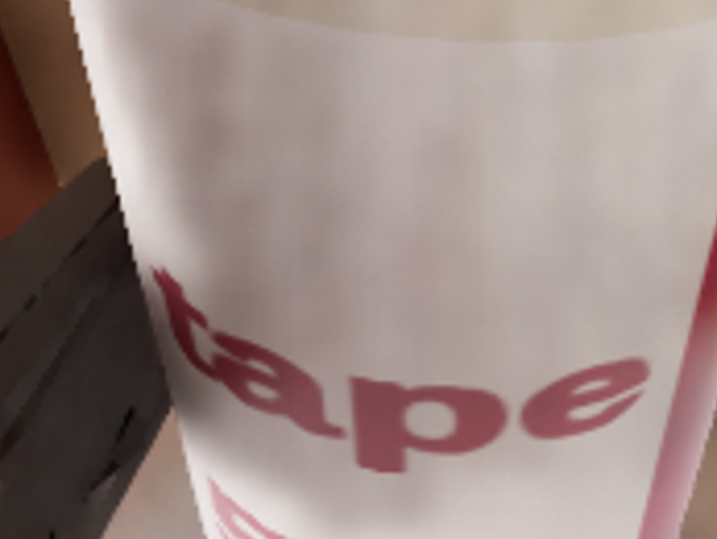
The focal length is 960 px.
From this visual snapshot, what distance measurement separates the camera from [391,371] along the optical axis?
0.047 meters

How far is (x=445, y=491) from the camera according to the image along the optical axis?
0.176 ft

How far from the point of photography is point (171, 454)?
101 millimetres

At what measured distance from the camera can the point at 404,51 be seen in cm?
3.4

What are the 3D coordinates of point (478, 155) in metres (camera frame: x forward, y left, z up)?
(0.037, -0.005, 0.004)

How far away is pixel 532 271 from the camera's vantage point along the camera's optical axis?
0.137ft

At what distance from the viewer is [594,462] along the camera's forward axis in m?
0.054

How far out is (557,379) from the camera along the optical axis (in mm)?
48

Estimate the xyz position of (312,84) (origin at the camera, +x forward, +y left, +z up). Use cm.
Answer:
(3.7, 0.2, 0.7)

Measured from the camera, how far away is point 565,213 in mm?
40

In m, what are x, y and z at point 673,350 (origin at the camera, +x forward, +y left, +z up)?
(0.050, -0.017, -0.004)

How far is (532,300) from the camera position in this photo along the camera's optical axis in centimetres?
4.3
